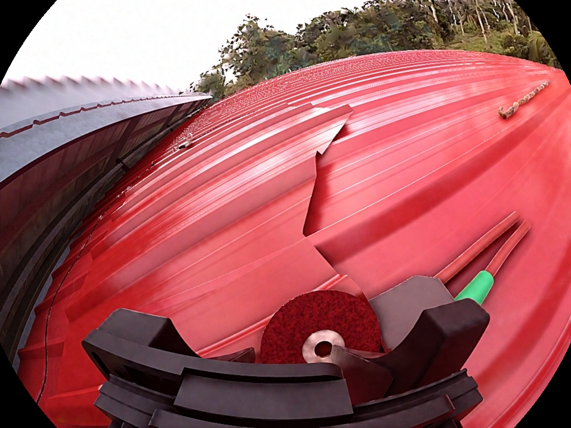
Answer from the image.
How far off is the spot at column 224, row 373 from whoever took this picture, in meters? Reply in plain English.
Maybe 0.029 meters.

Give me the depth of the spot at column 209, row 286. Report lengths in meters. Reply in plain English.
Depth: 0.265 meters.

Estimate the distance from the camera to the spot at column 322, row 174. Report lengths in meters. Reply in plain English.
Depth: 0.445 meters.

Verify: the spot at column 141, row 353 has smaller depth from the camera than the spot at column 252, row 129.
Yes.

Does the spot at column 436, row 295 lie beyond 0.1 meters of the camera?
Yes.

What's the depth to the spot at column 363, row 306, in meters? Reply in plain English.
0.162 meters or so.

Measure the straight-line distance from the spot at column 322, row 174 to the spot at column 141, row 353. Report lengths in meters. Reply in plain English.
Somewhere around 0.443 meters.

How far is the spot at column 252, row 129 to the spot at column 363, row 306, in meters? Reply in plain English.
roughly 0.814 meters

